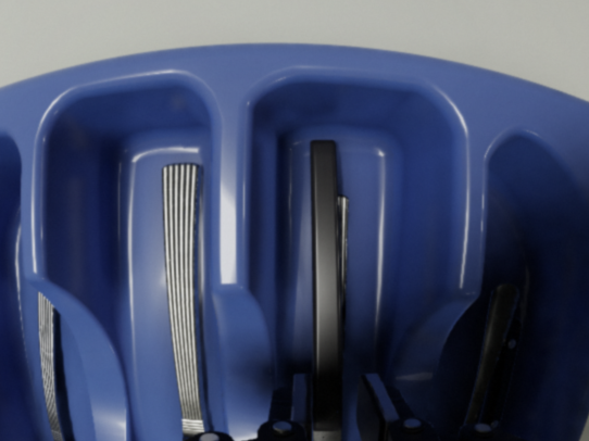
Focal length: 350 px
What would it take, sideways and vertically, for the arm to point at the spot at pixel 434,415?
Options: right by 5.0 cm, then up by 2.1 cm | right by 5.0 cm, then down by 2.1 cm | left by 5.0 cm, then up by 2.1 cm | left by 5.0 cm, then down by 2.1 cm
right by 5.0 cm, then down by 2.1 cm
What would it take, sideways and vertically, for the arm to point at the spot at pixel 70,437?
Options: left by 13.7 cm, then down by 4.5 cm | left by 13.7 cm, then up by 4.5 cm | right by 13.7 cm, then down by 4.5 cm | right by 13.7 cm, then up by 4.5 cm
left by 13.7 cm, then down by 4.5 cm
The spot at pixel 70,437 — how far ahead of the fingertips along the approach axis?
1.6 cm
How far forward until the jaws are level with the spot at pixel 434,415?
1.6 cm
